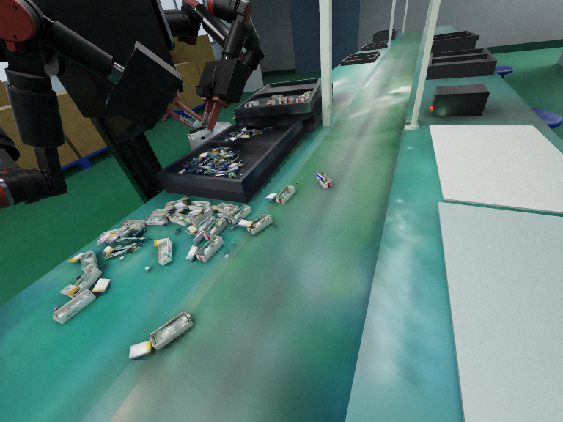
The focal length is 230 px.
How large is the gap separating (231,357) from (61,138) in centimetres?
49.8

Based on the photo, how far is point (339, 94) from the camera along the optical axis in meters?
1.32

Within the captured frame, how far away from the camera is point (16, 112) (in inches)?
14.94

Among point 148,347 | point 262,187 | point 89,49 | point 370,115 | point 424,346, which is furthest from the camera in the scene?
point 370,115

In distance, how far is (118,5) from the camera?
63.8cm

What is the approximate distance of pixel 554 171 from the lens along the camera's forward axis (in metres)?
0.50

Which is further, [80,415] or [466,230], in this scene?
[466,230]

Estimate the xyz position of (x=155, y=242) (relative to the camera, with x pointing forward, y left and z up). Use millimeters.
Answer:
(508, 278, -69)

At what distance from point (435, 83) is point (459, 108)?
52.5 centimetres

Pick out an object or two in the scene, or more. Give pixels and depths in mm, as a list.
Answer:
- assembly (86, 263): 494 mm
- black box (467, 106): 786 mm
- pale bar (324, 33): 770 mm

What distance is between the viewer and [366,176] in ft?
2.04

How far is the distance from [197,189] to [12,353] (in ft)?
1.45

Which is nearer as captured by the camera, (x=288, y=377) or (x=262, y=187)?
(x=288, y=377)

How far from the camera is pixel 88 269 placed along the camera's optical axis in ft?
1.54

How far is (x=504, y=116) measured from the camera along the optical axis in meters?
0.76

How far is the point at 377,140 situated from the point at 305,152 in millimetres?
249

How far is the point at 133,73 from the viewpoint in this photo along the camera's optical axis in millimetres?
442

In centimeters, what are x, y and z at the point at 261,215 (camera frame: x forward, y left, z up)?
(55.3, 4.8, -1.1)
